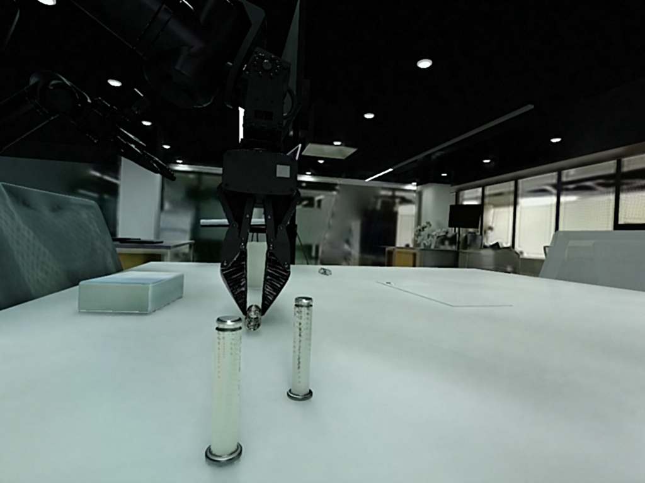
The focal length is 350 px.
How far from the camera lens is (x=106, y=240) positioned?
0.768 m

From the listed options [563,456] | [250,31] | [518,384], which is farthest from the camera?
[250,31]

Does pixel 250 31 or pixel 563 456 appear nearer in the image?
pixel 563 456

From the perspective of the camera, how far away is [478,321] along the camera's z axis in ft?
1.397

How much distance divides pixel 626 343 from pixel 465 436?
30.2cm

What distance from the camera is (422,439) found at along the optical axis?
0.536ft

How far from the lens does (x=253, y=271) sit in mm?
606

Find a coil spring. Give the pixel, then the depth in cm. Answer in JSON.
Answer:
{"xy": [249, 312], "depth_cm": 34.1}

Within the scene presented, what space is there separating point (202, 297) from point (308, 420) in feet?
1.229

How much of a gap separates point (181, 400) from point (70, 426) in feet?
0.163

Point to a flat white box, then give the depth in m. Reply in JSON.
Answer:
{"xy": [118, 299], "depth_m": 0.391}

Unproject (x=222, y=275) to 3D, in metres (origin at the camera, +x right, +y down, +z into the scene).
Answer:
(-0.103, 0.035, 0.356)

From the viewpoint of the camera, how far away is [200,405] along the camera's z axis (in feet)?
0.615

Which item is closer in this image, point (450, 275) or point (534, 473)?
point (534, 473)

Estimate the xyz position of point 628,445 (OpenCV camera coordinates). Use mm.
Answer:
(146, 98, 166)

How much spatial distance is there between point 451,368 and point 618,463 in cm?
11.3

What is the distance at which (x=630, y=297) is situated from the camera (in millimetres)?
711

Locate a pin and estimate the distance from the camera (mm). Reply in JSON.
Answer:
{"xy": [225, 416], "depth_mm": 140}

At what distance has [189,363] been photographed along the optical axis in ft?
0.813

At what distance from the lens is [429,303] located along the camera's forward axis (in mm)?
537
